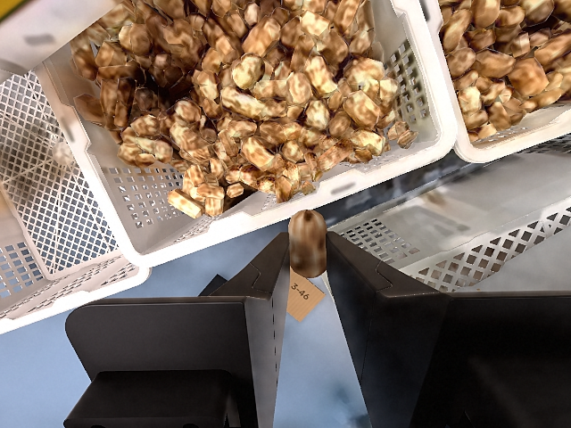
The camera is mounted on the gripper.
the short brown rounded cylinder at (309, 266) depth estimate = 103 millimeters.
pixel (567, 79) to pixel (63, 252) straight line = 783 millimeters.
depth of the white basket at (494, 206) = 282 millimeters.
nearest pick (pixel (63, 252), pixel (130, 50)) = Pixel (130, 50).
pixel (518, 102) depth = 277 millimeters.
